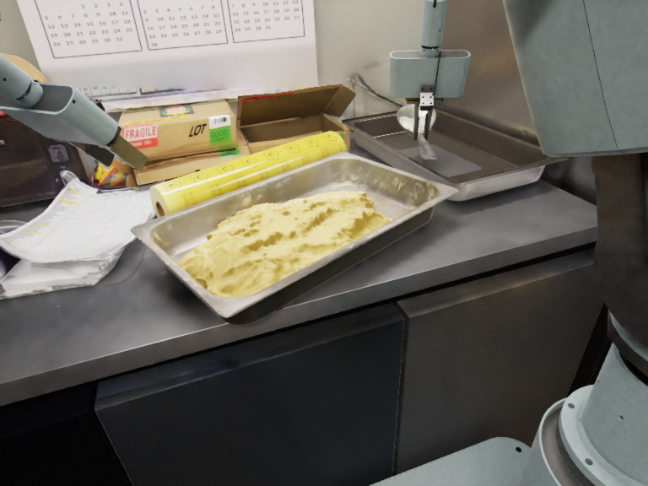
How far apart are the yellow cling film roll seen at (278, 164) and the metal tray seen at (391, 184) in real space, point to point?
The distance of the yellow cling film roll seen at (278, 164) from the metal tray seen at (391, 184) is about 25.3 cm.
How long is the yellow cling film roll seen at (278, 164) at its longest point?
Lengthwise, the yellow cling film roll seen at (278, 164) comes in at around 46.9 cm.
